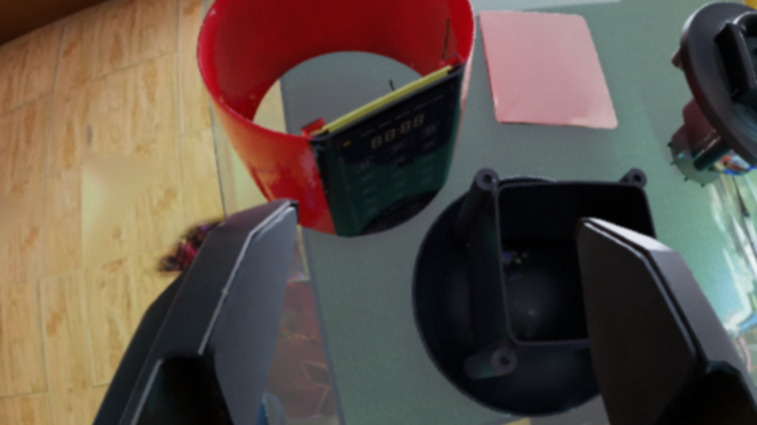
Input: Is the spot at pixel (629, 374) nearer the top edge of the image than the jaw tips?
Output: No.
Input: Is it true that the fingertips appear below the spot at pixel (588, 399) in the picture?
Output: No.
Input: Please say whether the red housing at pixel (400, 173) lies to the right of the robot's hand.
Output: no
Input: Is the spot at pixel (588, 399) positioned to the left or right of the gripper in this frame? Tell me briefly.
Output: Easy: right.
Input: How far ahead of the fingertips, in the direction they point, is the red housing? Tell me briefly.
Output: Around 22.5 centimeters forward.
